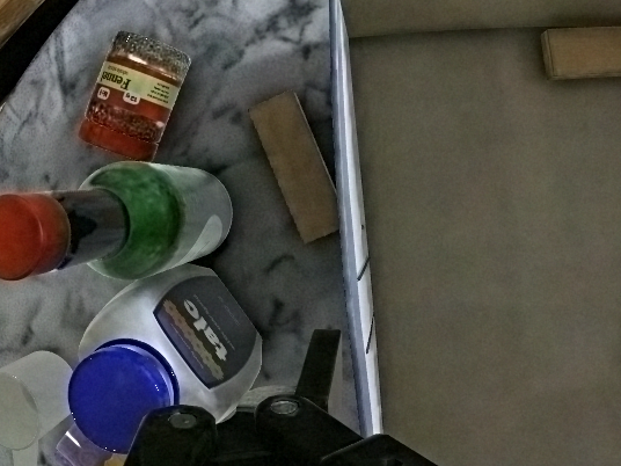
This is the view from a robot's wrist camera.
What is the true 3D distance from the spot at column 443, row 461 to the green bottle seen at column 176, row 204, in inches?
8.2 in

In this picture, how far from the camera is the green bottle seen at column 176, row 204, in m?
0.238 m

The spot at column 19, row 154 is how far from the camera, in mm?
343 mm

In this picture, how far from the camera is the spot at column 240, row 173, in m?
0.329 m

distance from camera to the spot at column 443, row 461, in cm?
32.4 cm

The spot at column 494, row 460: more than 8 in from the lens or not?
yes

